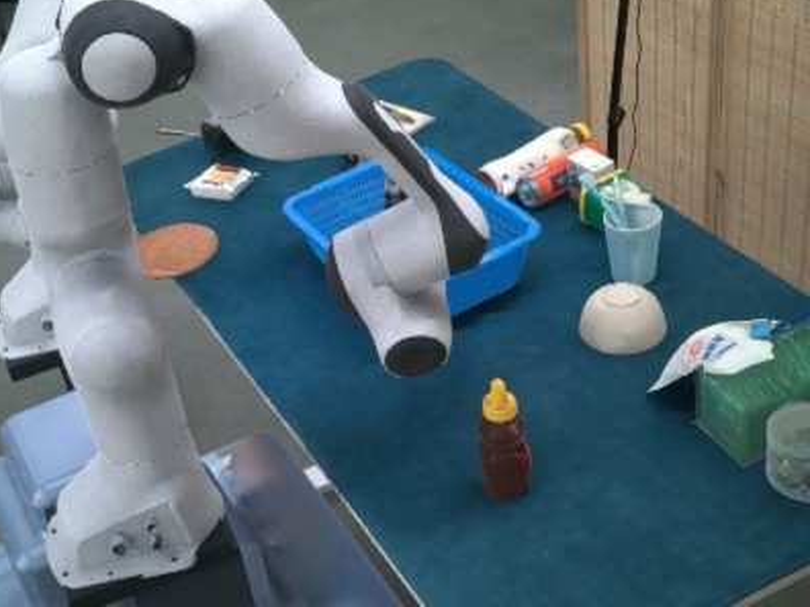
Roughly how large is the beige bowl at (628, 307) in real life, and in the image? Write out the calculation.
Physical size: about 11.0 cm
Edge pixels: (580, 318), (664, 318)
Size in the image = 664 - 580 = 84 px
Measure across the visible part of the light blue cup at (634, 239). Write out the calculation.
Physical size: about 6.8 cm
Edge pixels: (608, 239), (658, 239)
Size in the image = 658 - 608 = 50 px
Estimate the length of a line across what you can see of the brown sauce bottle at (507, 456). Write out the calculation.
Physical size: about 6.0 cm
Edge pixels: (478, 458), (529, 455)
Size in the image = sqrt((529 - 478)^2 + (458 - 455)^2) = 51 px
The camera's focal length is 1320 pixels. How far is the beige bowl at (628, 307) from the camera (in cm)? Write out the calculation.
Depth = focal length * physical size / size in the image = 1320 * 11.0 / 84 = 172.9 cm
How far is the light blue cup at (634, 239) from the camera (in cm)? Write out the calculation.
Depth = focal length * physical size / size in the image = 1320 * 6.8 / 50 = 179.5 cm
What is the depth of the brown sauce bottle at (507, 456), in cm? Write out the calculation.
Depth = focal length * physical size / size in the image = 1320 * 6.0 / 51 = 155.3 cm
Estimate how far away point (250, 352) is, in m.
1.925
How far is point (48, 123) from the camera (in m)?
1.276
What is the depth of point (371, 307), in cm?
143.4
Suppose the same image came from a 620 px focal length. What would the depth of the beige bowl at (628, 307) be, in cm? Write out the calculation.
Depth = focal length * physical size / size in the image = 620 * 11.0 / 84 = 81.2 cm
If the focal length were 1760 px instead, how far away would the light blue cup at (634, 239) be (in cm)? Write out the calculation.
Depth = focal length * physical size / size in the image = 1760 * 6.8 / 50 = 239.4 cm
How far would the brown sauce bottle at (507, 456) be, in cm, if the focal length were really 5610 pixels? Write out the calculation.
Depth = focal length * physical size / size in the image = 5610 * 6.0 / 51 = 660.0 cm
